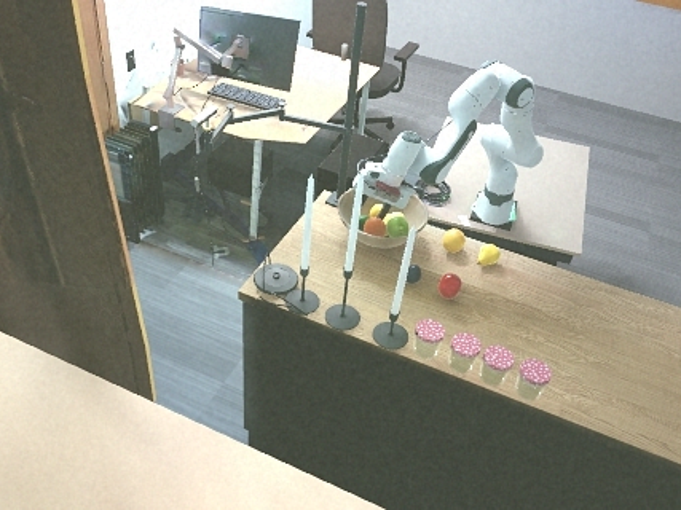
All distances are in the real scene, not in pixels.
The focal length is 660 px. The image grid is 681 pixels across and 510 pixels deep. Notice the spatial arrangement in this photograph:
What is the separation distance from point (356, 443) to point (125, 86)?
85.17 inches

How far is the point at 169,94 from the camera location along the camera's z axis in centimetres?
320.2

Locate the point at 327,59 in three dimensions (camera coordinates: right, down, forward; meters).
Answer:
(-0.075, -1.147, 3.894)

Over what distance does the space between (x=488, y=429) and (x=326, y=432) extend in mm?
622

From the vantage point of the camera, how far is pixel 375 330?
2.019 m

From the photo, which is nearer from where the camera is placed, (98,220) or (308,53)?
(98,220)

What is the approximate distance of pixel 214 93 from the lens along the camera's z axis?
11.230 feet

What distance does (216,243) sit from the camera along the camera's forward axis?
355.7 cm

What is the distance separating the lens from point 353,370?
209.5 cm

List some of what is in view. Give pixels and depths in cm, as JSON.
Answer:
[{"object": "keyboard", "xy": [259, 98], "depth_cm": 341.9}, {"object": "tall dark candle holder", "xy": [348, 319], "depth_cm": 204.1}, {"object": "glass jar", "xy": [492, 378], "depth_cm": 187.0}, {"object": "white candle", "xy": [348, 257], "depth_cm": 188.8}]

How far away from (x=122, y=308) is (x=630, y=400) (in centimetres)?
174.4

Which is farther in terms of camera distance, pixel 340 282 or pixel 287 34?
pixel 287 34

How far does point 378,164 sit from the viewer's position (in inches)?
87.99

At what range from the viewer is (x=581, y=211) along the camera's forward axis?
288.1 cm

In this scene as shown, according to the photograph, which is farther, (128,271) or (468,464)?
(128,271)

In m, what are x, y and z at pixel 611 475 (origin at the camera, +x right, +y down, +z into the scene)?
(0.767, 0.625, 1.890)

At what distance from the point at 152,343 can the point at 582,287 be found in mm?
1843

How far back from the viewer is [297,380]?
224.5 cm
